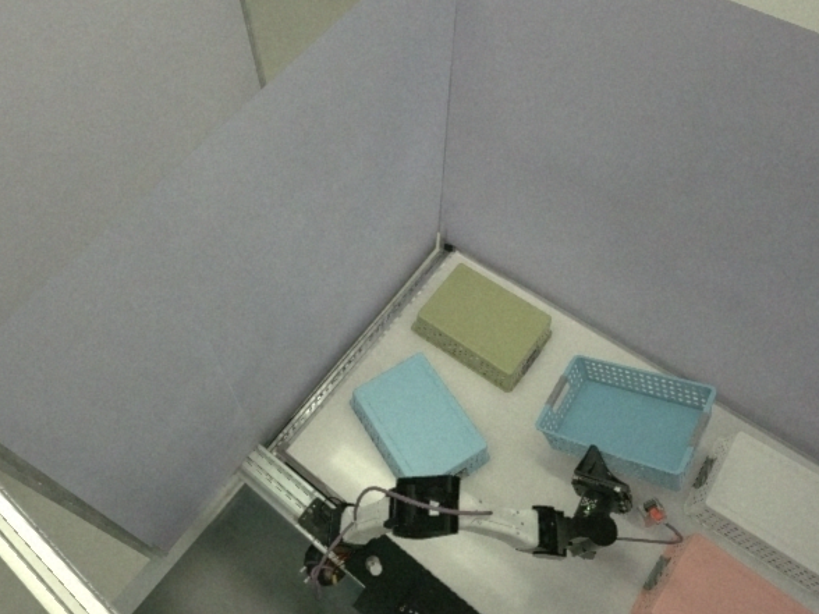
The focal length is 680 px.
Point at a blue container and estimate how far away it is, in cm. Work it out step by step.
Pixel: (672, 444)
Edges: (553, 389), (700, 441)
Span in pixels = sqrt((700 - 553)**2 + (441 - 389)**2) = 156 px
True span ~ 30.1 cm
Distance from the camera = focal length * true span / span in pixels = 680 * 30.1 / 156 = 131.2 cm
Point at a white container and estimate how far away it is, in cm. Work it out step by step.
Pixel: (770, 494)
Edges: (754, 558), (806, 467)
Span in pixels = sqrt((806 - 754)**2 + (558 - 467)**2) = 105 px
True span ~ 21.5 cm
Distance from the camera = focal length * true span / span in pixels = 680 * 21.5 / 105 = 139.2 cm
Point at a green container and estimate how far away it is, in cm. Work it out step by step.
Pixel: (488, 334)
Edges: (434, 293), (535, 359)
Span in pixels = sqrt((535 - 434)**2 + (359 - 293)**2) = 121 px
True span ~ 29.5 cm
Distance from the camera = focal length * true span / span in pixels = 680 * 29.5 / 121 = 165.8 cm
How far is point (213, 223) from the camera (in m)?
0.972
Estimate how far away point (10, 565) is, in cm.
50.3
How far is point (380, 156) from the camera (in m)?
1.332
